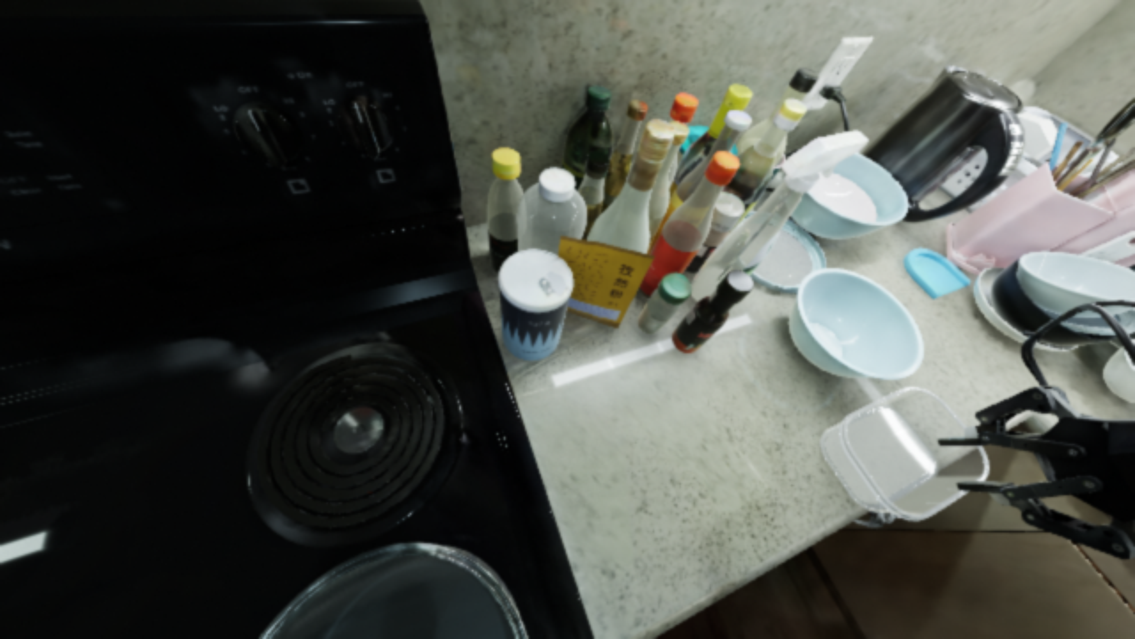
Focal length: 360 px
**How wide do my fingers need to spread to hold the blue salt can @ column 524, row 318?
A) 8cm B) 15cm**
A

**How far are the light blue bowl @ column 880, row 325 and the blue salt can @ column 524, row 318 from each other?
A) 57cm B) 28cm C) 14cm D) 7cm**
A

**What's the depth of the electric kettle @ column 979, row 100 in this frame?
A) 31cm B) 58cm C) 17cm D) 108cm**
B

